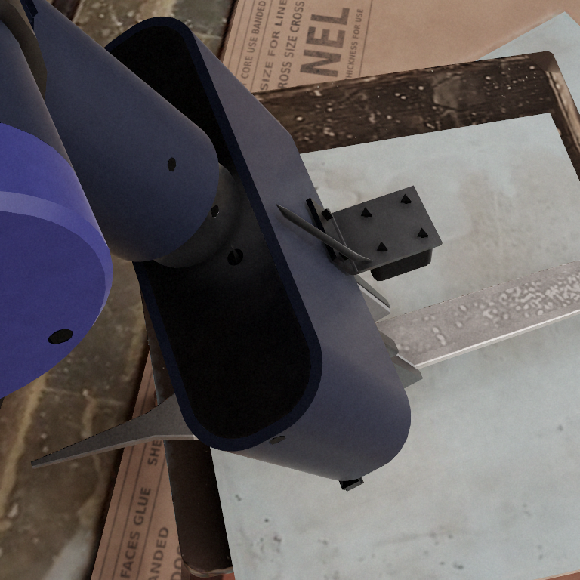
Question: Estimate the distance from the camera to the spot at pixel (513, 296). Write numbers in words.
Answer: forty-nine centimetres

Question: Distance of the spot at pixel (365, 204) relative to the spot at pixel (165, 510)? Write numbers in words.
Answer: sixty-eight centimetres

Question: Say the depth of the spot at pixel (509, 76). Write numbers in words.
Answer: sixty-six centimetres

Question: What is the depth value of the spot at pixel (376, 230)? Write numbers in words.
Answer: thirty-eight centimetres

Question: what depth is the spot at pixel (365, 204) at
Write numbers in words.
Answer: thirty-eight centimetres

